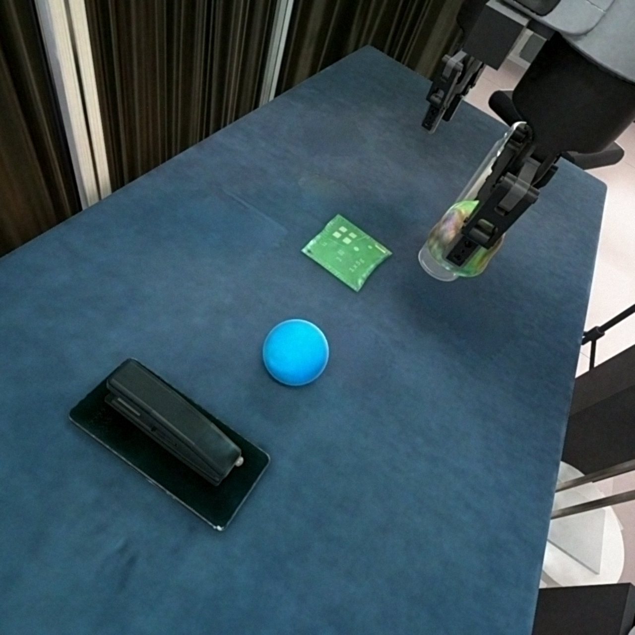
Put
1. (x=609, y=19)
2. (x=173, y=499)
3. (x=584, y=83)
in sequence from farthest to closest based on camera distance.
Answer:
1. (x=173, y=499)
2. (x=584, y=83)
3. (x=609, y=19)

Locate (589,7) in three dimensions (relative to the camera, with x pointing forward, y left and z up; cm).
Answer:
(22.5, -14.3, 16.3)

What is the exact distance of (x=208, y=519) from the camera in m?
0.335

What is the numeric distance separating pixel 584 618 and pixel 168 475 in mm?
436

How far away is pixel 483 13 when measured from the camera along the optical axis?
24.3cm

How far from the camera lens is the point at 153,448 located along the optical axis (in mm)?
352

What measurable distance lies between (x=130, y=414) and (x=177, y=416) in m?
0.056

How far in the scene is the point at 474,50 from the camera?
10.08 inches

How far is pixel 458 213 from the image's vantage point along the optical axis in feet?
1.201

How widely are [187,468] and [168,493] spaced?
0.91 inches

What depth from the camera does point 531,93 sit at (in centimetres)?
27.3

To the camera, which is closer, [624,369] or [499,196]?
[499,196]

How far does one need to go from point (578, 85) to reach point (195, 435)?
0.336 m

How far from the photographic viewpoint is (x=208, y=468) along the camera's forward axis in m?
0.322

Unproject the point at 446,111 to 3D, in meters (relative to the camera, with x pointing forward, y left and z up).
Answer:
(0.626, -0.188, 0.301)

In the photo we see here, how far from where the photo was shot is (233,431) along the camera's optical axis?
37.8cm

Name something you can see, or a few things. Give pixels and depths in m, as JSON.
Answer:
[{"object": "black stapler", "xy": [172, 413], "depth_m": 0.315}, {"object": "green packet", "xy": [349, 263], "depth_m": 0.539}, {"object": "blue ball", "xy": [294, 347], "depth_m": 0.383}]

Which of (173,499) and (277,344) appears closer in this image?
(173,499)
